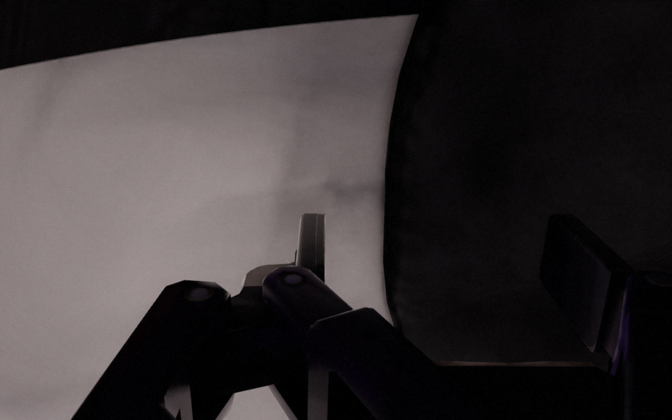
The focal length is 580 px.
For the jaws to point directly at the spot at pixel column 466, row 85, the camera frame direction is up.
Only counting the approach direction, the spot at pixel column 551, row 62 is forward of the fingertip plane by 4.4 centimetres.
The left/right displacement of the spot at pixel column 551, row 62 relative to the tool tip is 4.6 centimetres to the right.
